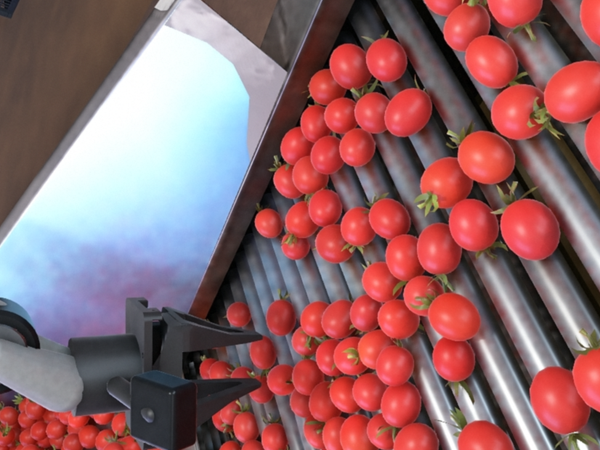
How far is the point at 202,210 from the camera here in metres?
0.65

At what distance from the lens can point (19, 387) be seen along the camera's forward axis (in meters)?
0.45

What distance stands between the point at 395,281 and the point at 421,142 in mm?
91

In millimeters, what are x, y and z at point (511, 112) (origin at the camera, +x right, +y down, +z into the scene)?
(101, -54, 336)

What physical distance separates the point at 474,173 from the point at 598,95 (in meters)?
0.08

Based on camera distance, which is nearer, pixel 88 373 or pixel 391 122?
pixel 391 122

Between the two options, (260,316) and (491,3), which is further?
(260,316)

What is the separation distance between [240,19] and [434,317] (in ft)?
6.12

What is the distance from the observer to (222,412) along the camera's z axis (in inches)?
29.26

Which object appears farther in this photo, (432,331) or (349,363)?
(349,363)

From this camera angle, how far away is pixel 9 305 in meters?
0.48

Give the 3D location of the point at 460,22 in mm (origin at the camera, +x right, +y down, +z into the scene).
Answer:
(85, -108, 374)

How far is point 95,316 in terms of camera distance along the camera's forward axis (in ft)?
2.62

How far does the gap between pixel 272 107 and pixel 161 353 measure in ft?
0.69

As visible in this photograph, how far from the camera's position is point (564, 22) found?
16.39 inches

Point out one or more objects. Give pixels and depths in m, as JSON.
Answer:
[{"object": "loose red cherry tomatoes", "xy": [571, 399], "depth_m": 0.314}, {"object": "cherry tomato", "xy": [485, 68], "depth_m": 0.360}]

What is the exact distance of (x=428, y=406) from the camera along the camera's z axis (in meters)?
0.43

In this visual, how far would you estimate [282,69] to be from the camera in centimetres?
53.0
